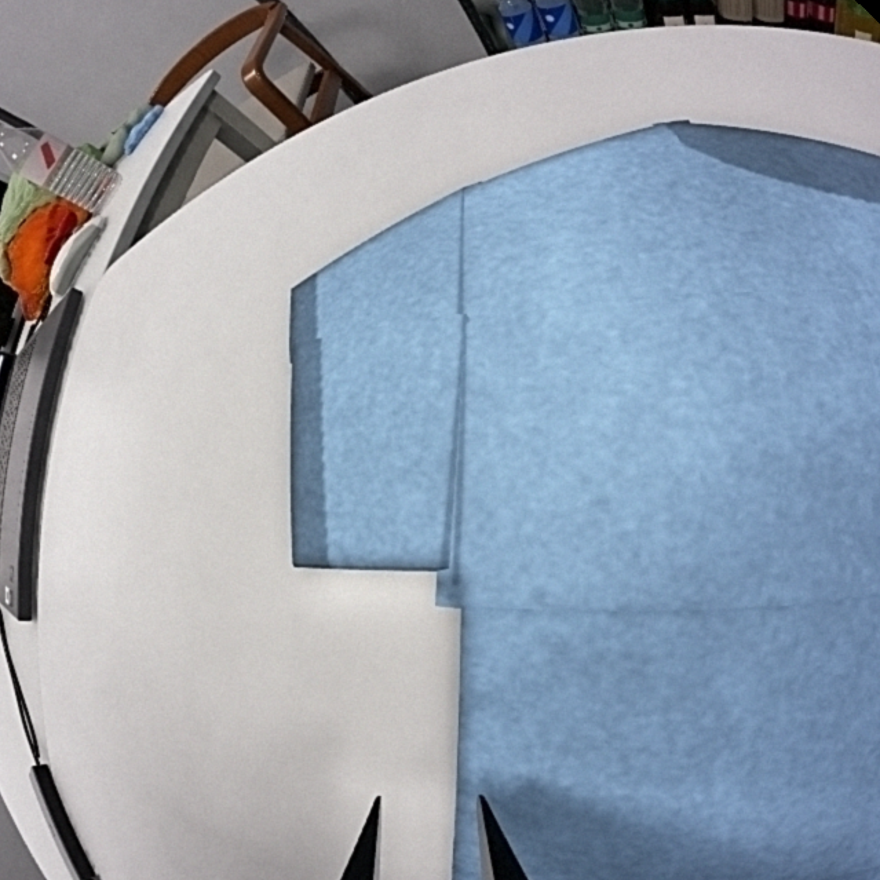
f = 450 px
1. Are the gripper fingertips closer than 37 in to the usb hub? Reply YES or NO.
YES
2. how far ahead of the gripper tips is the point at [546, 438] along its axis
~1.7 in
3. Which direction along each gripper axis, and how far, to get the fingertips on the point at [278, 159]?
Left 3.2 in; up 8.3 in; forward 7.5 in
